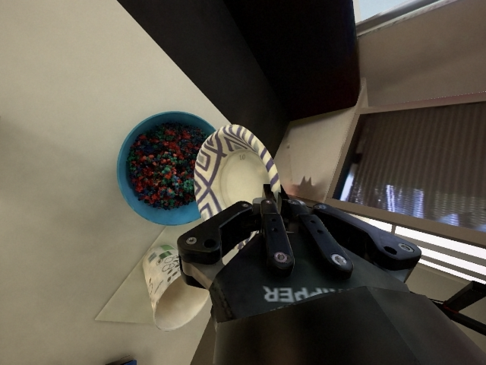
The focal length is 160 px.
Query: Need to know: does aligning with the blue bowl near (125, 185) require a leftward move of the jaws? (yes/no)
Result: Yes
Query: Measured only along the gripper's pointing direction, how far away from the fingertips is the blue bowl near (125, 185) in millimeters?
Result: 40
